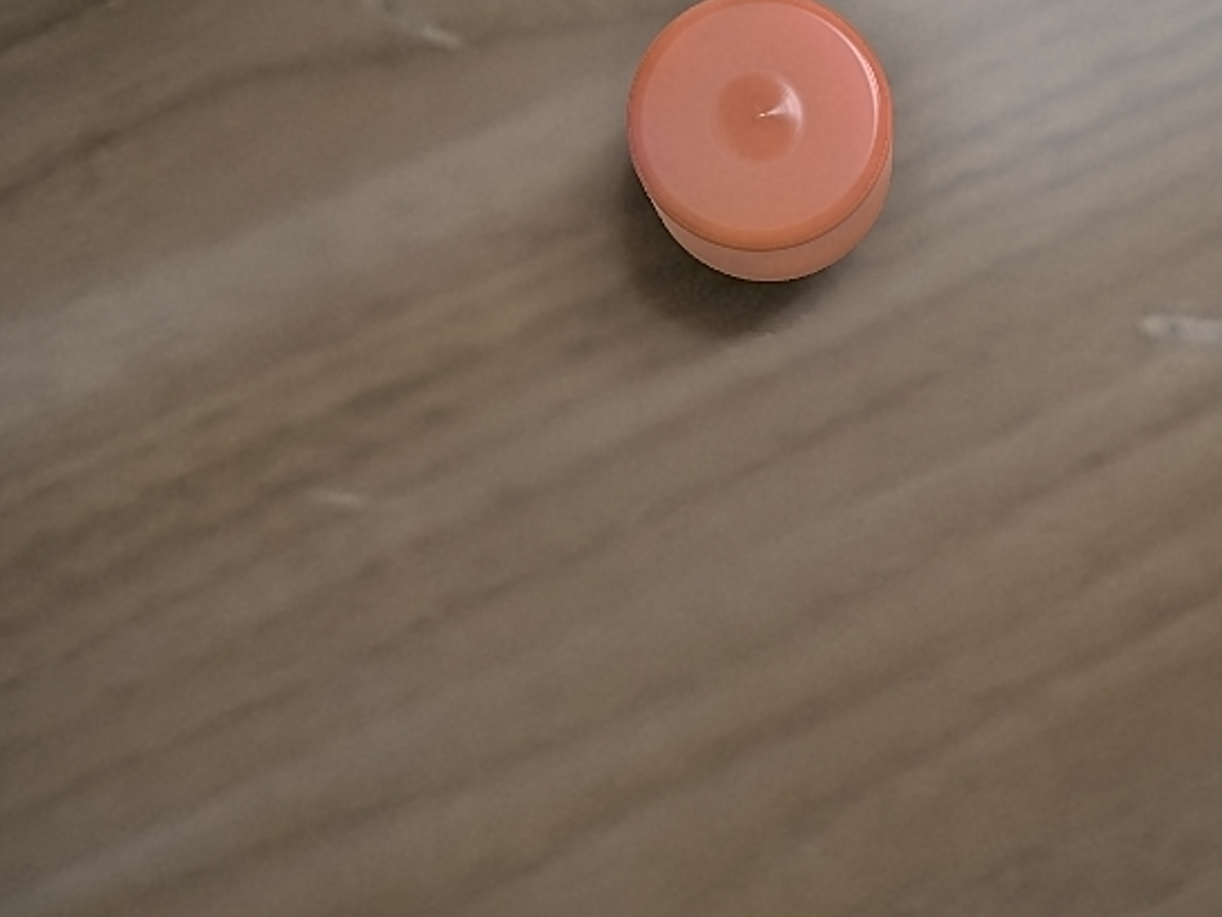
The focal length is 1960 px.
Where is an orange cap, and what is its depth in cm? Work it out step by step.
Location: (710, 148)
Edges: (627, 134), (891, 134)
Size in pixels = 891 − 627 = 264 px
Actual size ≈ 2.6 cm
Depth = focal length × actual size ÷ size in pixels = 1960 × 2.6 ÷ 264 = 19.3 cm
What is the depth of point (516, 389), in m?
0.214
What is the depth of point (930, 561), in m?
0.212
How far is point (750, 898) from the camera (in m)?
0.208
